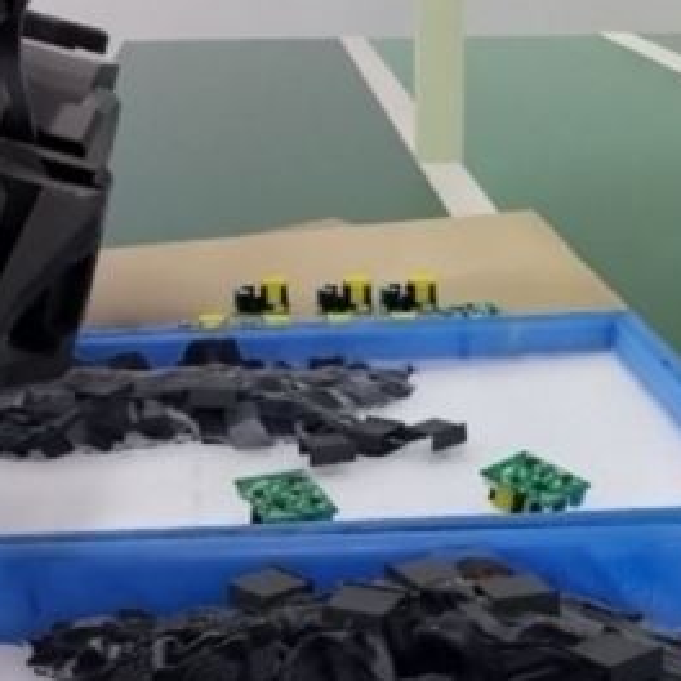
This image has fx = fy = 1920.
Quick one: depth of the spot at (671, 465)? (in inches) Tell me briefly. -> Estimated at 34.3 inches.
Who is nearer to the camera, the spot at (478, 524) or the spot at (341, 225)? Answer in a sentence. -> The closer one is the spot at (478, 524).
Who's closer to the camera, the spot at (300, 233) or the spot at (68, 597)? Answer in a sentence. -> That's the spot at (68, 597).
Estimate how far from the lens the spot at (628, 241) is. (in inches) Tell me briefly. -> Roughly 57.8 inches from the viewpoint.
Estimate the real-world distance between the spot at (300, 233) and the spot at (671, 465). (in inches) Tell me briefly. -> Approximately 23.9 inches.
